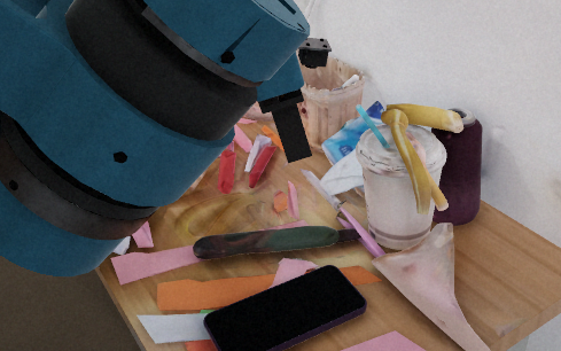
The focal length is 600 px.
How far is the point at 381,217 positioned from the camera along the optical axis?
628 millimetres

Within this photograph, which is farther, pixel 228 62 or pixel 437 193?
pixel 437 193

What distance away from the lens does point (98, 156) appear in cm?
21.7

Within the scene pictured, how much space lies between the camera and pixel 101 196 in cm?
23.5

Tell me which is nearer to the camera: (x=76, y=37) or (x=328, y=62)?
(x=76, y=37)

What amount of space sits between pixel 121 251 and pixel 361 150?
0.292 meters

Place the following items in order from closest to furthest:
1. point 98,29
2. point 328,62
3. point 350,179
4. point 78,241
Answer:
1. point 98,29
2. point 78,241
3. point 350,179
4. point 328,62

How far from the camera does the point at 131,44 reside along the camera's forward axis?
20.4 centimetres

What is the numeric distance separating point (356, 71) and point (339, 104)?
6.5 cm

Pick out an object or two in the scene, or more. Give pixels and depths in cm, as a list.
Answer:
- pale pink bag [433,283]: 56.5 cm
- banana peel [398,126]: 57.4 cm
- orange paper sheet [193,298]: 60.3 cm
- dark phone [232,329]: 55.1 cm

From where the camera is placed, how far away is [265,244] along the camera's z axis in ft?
2.108

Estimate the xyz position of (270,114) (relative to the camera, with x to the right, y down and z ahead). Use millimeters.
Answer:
(-15, -92, 900)

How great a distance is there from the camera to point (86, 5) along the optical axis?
0.213m

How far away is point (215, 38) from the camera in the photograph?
0.203 m

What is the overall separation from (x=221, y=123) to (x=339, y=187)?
0.500 m

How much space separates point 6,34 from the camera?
0.204 m

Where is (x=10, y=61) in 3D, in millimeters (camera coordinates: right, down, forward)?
(-93, -39, 210)
